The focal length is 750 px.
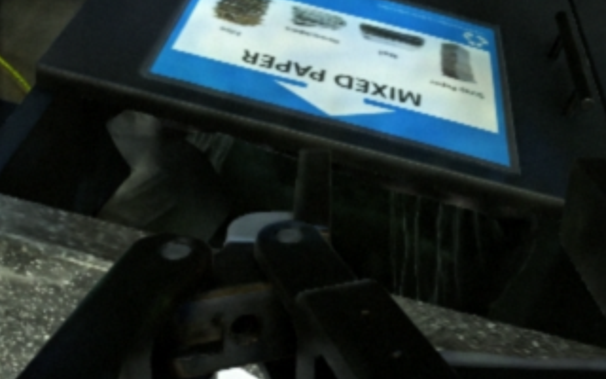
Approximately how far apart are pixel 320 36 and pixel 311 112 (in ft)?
0.373

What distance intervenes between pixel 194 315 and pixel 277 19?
557 millimetres

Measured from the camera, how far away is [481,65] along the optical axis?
66.8cm

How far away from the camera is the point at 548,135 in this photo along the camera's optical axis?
61.3 centimetres

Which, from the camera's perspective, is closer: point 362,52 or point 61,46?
point 61,46

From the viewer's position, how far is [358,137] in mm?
554

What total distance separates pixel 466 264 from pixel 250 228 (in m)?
0.595

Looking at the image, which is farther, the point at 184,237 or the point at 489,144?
the point at 489,144

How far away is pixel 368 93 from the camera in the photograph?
0.594 metres

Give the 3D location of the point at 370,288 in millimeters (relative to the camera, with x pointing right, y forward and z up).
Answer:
(9, 105, -14)

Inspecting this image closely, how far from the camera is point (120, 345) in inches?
3.90

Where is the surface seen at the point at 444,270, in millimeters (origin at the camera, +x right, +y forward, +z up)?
(141, 757, -80)

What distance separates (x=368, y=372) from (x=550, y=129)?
1.872ft

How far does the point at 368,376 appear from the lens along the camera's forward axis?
8.8 centimetres

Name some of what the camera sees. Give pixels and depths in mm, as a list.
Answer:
- bin cabinet door (326, 18): 673 mm

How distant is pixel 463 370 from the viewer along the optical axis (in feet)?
0.328

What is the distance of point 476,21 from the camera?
2.392 feet

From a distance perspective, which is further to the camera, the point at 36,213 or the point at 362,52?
the point at 362,52
